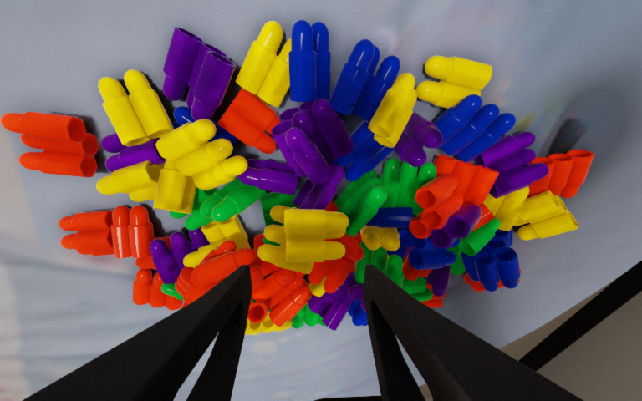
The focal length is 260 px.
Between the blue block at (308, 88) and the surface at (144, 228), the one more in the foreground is the blue block at (308, 88).
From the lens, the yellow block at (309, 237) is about 168 mm away.
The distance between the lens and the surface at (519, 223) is 223 mm.
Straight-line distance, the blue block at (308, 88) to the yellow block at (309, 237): 89 mm.
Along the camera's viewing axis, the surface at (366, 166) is 183 mm out.
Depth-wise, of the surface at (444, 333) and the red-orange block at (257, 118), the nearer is the surface at (444, 333).
